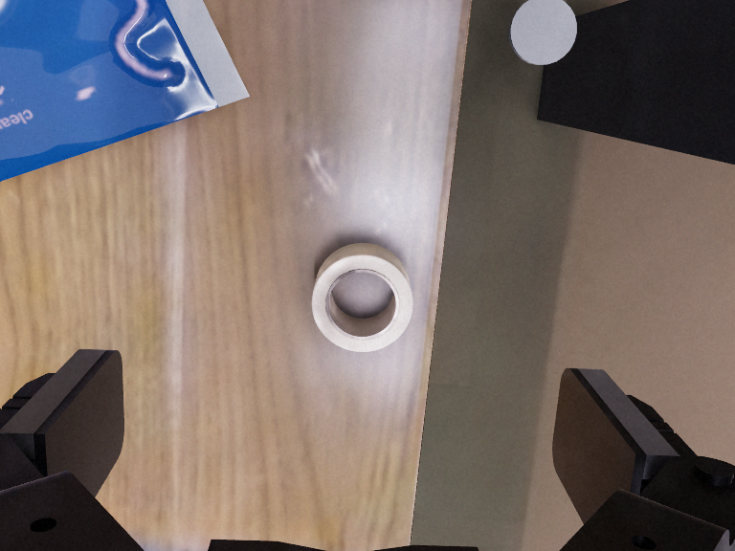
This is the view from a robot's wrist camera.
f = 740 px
> As seen in the photo, which lies farther from the camera: the spot at pixel (77, 106) or the spot at pixel (565, 519)?
spot at pixel (565, 519)
> Estimate depth: the spot at pixel (514, 213). Measure in millimetres. Leave out the unit.
1182
> Find the depth of the spot at pixel (478, 220). Measure in millimetres. Leave out the unit.
1185
> Roughly how far is the spot at pixel (589, 472) from the spot at pixel (77, 106) in the actual scene in millimetres? Leave out the unit.
241
> Camera-to-spot at pixel (589, 472) range in millimetres? Leave out the unit.
128
> Could you estimate how far the spot at pixel (437, 236) is from the camera in millimetres? Leave out the unit.
305
